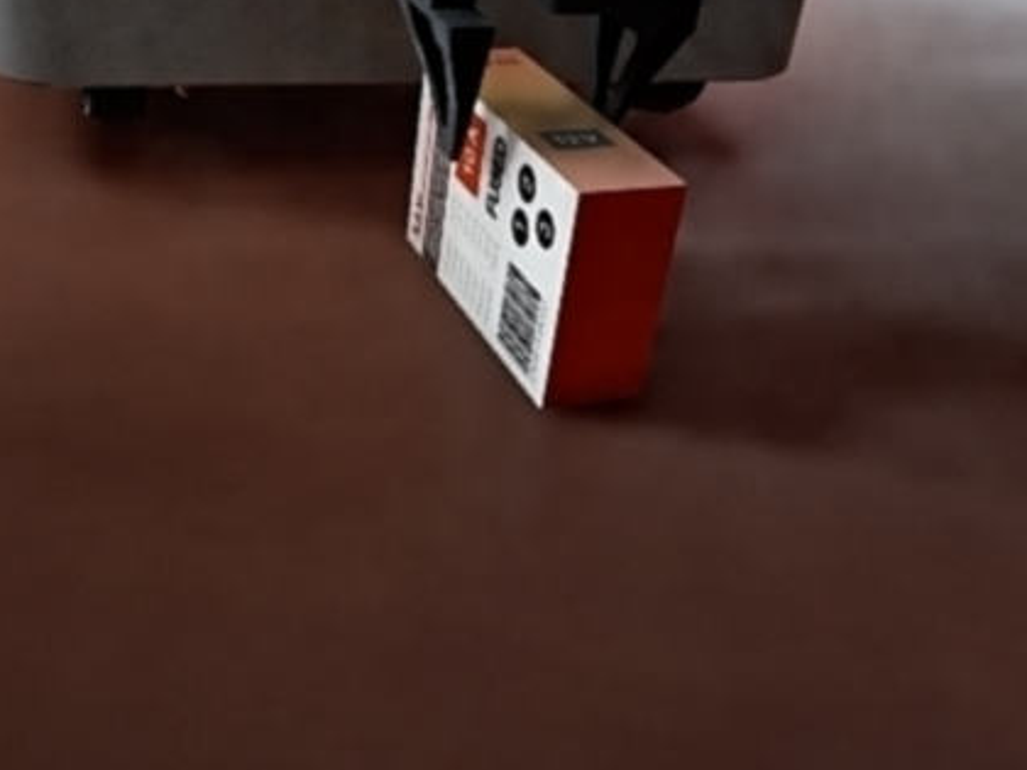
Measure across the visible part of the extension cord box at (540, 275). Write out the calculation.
Real size ≈ 15.1 cm
Opposite edges: (528, 391), (560, 83)
Size in the image = √((560 − 528)² + (391 − 83)²) = 310 px
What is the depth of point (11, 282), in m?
0.64
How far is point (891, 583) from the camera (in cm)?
49.5
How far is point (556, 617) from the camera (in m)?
0.47
